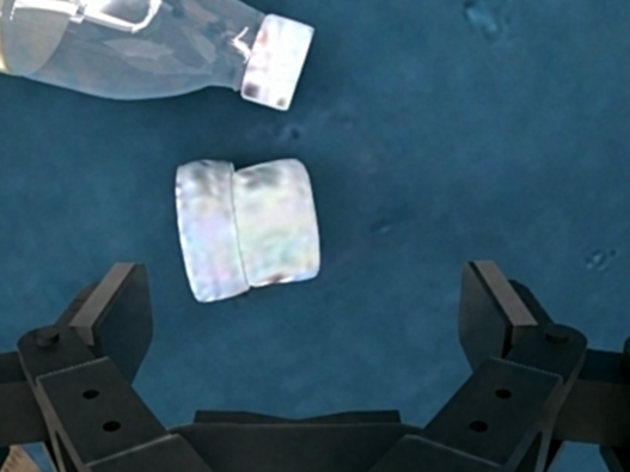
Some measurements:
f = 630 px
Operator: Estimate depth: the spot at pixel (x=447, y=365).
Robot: 30.0 cm
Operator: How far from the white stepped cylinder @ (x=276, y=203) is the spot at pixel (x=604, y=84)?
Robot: 15.2 cm
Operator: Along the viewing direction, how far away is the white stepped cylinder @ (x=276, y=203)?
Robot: 22.4 cm
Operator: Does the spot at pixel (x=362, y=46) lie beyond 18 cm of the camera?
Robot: Yes
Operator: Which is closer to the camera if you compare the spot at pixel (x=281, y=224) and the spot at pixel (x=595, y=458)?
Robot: The spot at pixel (x=281, y=224)
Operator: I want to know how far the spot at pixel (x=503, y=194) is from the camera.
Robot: 26.7 cm
